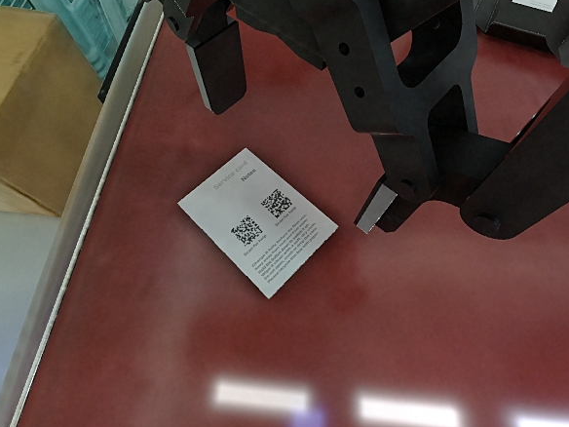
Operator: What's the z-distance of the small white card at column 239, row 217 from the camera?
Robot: Roughly 15.9cm from the viewpoint.
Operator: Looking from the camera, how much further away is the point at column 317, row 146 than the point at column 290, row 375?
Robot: That's about 4.8cm.
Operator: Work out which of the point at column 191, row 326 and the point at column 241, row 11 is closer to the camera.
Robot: The point at column 241, row 11 sits closer.
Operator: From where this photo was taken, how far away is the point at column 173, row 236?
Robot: That's 16.0cm.
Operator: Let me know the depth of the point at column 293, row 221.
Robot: Looks like 15.8cm.
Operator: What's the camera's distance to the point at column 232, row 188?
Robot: It's 16.6cm away.
